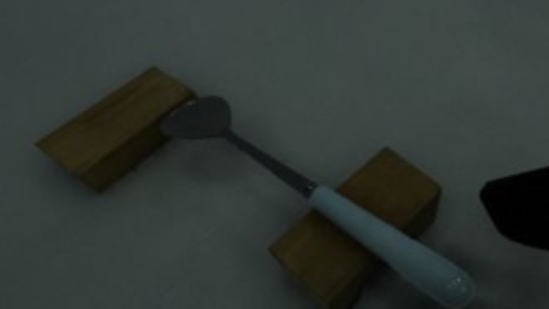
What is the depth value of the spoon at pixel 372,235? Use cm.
11.0 cm
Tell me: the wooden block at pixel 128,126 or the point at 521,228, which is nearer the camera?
The point at 521,228
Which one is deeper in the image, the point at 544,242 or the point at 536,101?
The point at 536,101
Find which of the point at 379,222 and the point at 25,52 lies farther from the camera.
The point at 25,52
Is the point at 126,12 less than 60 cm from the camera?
Yes
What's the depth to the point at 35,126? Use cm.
23.8 cm
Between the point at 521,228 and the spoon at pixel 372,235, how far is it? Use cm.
4.7 cm
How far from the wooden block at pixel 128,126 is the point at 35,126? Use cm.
6.0 cm
